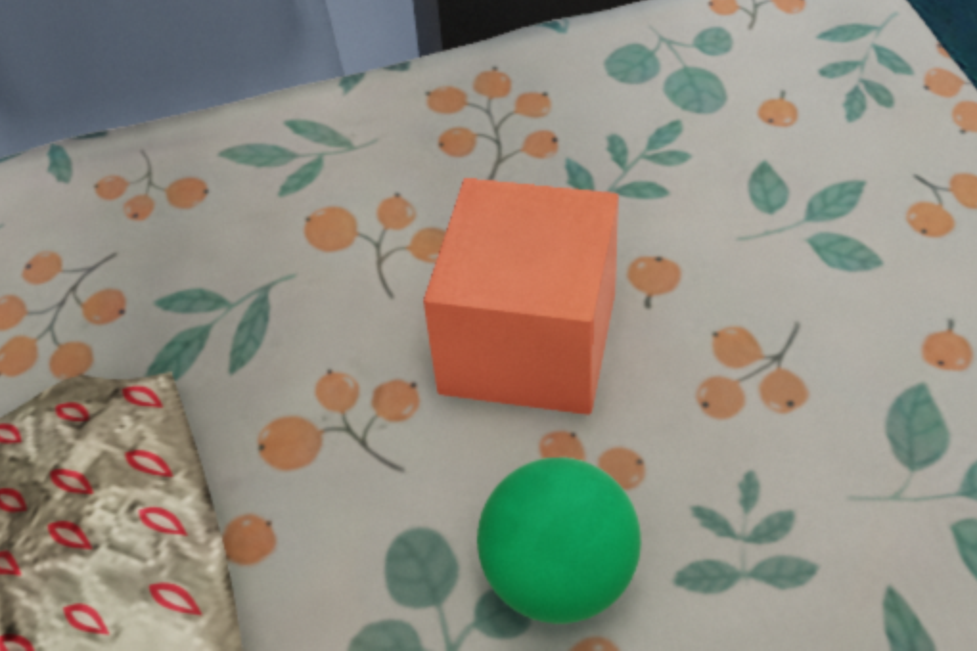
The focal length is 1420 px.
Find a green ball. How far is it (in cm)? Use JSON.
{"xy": [560, 540], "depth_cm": 51.4}
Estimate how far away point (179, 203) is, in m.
0.708
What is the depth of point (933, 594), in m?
0.556
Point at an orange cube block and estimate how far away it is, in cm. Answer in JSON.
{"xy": [502, 309], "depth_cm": 57.1}
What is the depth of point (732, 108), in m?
0.734
